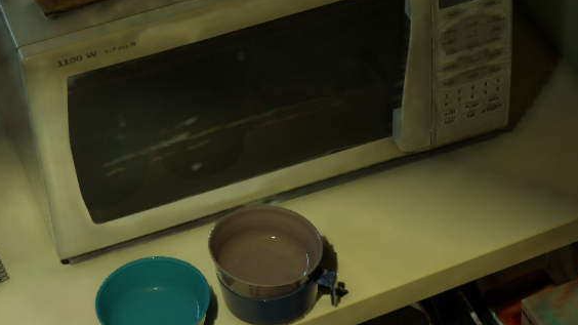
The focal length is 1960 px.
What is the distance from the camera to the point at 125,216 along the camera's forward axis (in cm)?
206.6

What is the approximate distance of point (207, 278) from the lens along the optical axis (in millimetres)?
2078

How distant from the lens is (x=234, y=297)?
1.998 m

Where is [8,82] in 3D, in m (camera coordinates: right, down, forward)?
(-0.294, -0.084, 2.067)

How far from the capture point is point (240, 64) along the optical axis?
1.980 meters

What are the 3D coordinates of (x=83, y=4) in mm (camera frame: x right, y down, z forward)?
(-202, -155, 1931)

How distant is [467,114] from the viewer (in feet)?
7.030

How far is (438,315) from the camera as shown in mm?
2265

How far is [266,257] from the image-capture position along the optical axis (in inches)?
80.44

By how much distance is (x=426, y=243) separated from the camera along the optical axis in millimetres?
2093

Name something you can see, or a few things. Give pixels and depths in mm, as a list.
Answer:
- blue bowl [135,303]: 2050 mm
- white microwave [265,123]: 2045 mm
